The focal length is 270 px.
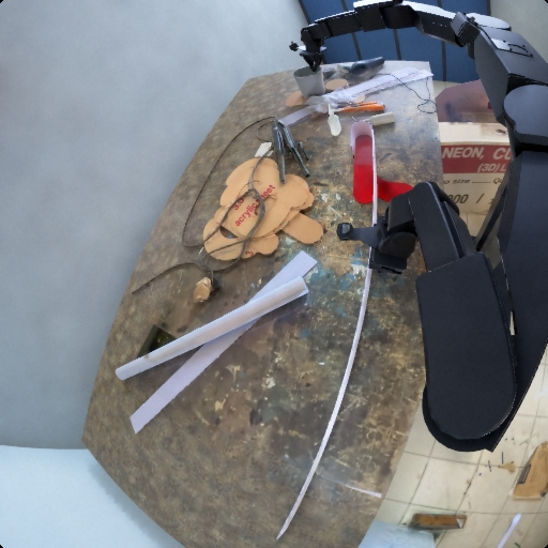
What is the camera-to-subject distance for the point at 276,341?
581 millimetres

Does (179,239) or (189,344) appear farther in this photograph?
(179,239)

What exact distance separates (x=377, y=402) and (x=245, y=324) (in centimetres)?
34.6

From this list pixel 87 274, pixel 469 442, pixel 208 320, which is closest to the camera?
pixel 469 442

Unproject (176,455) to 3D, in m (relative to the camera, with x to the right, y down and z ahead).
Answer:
(-0.260, 0.481, 0.556)

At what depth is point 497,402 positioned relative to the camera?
135 mm

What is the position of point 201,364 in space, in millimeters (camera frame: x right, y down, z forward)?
(-183, 229, 629)

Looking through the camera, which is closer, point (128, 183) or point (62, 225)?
point (62, 225)

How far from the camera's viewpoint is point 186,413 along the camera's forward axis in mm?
594

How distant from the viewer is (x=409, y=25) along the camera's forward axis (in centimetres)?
49.1

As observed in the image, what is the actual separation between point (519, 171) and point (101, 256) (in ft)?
4.039

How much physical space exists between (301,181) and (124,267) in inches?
32.65

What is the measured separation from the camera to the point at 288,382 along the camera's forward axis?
534 mm

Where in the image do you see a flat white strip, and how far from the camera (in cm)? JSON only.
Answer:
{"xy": [215, 345], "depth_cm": 63.4}

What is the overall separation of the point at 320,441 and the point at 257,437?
0.465 feet

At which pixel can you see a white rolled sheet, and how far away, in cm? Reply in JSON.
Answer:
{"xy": [153, 360], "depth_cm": 65.2}

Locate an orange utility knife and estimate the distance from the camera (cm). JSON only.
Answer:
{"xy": [358, 107], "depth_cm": 74.9}

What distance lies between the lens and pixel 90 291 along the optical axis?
90.2 centimetres

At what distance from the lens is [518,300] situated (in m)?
0.167

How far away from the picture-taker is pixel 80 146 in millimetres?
733
